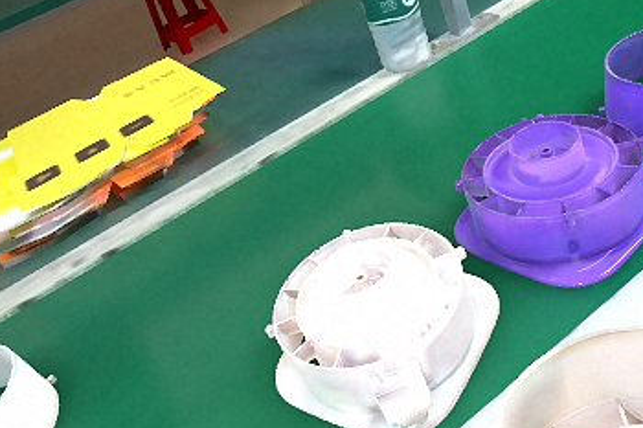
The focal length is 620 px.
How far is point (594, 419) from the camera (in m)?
0.28
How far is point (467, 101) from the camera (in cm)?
66.0
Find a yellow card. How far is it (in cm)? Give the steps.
Location: (101, 138)
Opposite edges: (9, 178), (203, 77)
Apparent size = sqrt((203 - 9)^2 + (178 - 77)^2) = 219 px
Physical size ≈ 25.3 cm
Distance from the camera = focal length * physical size / apparent size = 620 * 25.3 / 219 = 71.6 cm
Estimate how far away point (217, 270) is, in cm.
55.0
